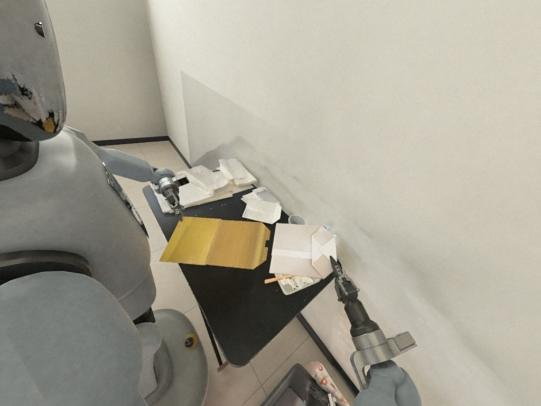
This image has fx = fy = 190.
Looking through the camera, point (238, 282) is about 72.2 centimetres away.
From where the picture was taken, the folded white paper bag located at (305, 257) is about 57.6 centimetres away.
distance from point (9, 197) to the folded white paper bag located at (305, 257) is roughly 56.5 centimetres
Comparing point (9, 197) with the yellow folded cardboard located at (234, 244), the nearer to the camera is point (9, 197).
The 3D distance between point (238, 282) and the yellow folded cardboard located at (234, 244) comes to 19.2 centimetres.
